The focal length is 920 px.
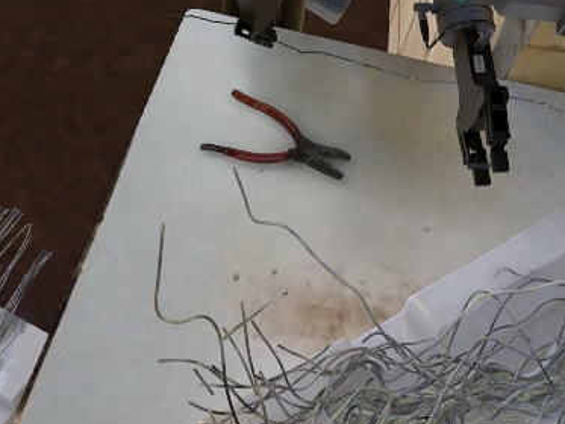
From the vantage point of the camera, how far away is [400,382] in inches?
35.31

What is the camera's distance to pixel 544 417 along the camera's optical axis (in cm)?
82.9

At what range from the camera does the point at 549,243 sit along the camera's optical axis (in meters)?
0.926

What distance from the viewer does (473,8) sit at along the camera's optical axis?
0.922 metres

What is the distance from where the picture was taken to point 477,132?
0.944 m

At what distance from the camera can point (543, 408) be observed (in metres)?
0.812

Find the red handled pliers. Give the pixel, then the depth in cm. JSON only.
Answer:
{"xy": [308, 155], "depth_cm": 120.4}

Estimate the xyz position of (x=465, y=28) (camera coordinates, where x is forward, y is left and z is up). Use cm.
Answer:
(92.3, -18.3, 18.4)

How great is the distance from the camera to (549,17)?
3.187ft

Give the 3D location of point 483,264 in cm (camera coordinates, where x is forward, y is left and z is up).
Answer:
(90.9, -19.9, -5.2)

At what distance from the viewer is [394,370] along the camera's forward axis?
87.0cm
